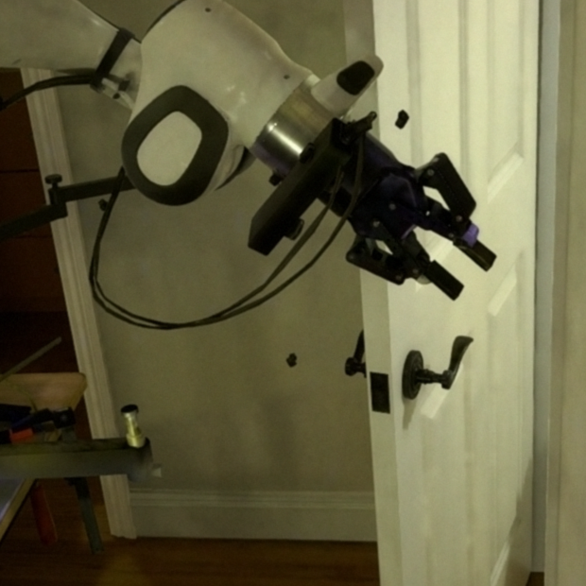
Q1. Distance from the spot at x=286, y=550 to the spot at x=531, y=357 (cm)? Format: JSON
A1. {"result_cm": 81}

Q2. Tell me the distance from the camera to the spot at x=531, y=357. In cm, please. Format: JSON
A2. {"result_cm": 201}

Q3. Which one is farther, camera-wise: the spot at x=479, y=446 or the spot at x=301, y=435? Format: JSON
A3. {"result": "spot at x=301, y=435"}

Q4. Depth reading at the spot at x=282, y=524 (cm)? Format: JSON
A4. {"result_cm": 242}

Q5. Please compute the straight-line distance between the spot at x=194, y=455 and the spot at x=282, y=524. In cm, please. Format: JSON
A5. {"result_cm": 28}

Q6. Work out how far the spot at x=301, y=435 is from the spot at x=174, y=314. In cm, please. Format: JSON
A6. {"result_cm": 42}

